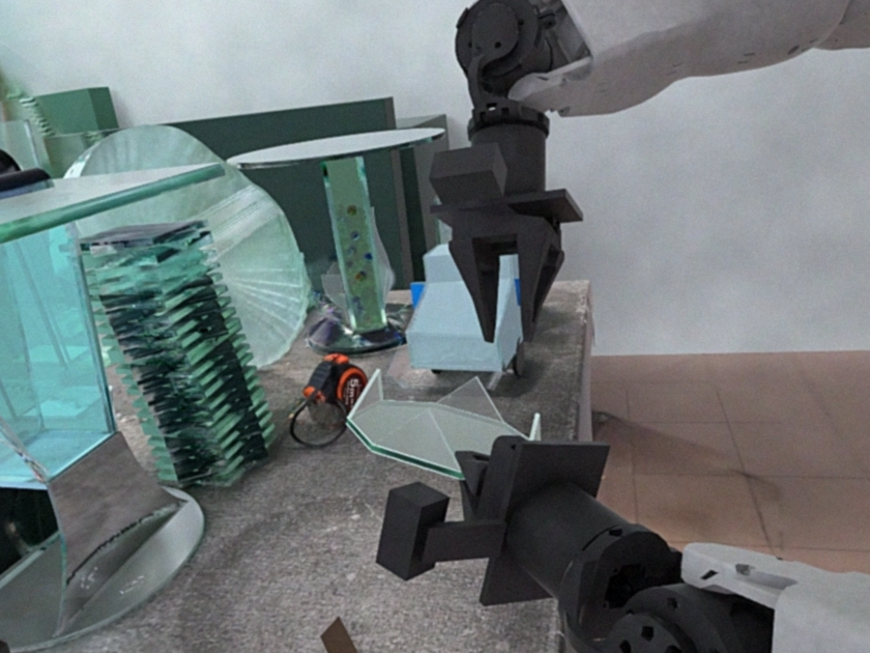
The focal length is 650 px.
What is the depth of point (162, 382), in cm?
58.4
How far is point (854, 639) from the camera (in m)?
0.202
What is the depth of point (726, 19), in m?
0.516
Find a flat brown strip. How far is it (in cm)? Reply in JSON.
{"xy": [337, 635], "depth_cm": 43.8}
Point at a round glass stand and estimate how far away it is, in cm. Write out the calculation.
Position in the image: (370, 284)
Edge pixels: (334, 136), (363, 354)
Apparent span = sqrt((363 - 334)^2 + (354 - 136)^2) = 220 px
Actual span ≈ 29.2 cm
Distance = focal length * actual span / apparent span = 650 * 29.2 / 220 = 86.3 cm
